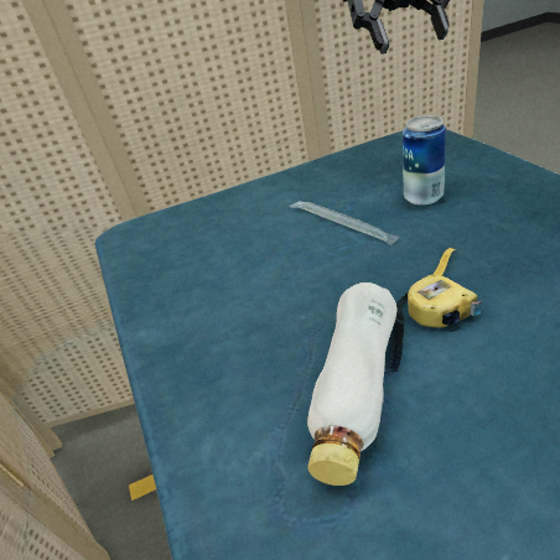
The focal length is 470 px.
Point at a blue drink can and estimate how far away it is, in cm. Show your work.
Pixel: (430, 129)
Endpoints: (402, 160), (444, 160)
Size in pixels = 444 − 402 = 42 px
Real size ≈ 6.1 cm
Depth = focal length × real size / size in pixels = 470 × 6.1 / 42 = 68.3 cm
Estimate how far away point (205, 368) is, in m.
0.530
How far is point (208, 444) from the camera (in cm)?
45.2
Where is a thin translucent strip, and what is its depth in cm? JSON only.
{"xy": [366, 228], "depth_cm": 68.4}
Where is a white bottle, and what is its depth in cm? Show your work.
Pixel: (356, 346)
Endpoints: (325, 362), (383, 375)
Size in pixels = √((383 − 325)² + (375 − 362)²) = 59 px
Real size ≈ 5.5 cm
Depth = focal length × real size / size in pixels = 470 × 5.5 / 59 = 43.8 cm
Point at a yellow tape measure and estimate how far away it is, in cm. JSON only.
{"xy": [435, 310], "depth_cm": 50.6}
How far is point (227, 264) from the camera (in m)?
0.685
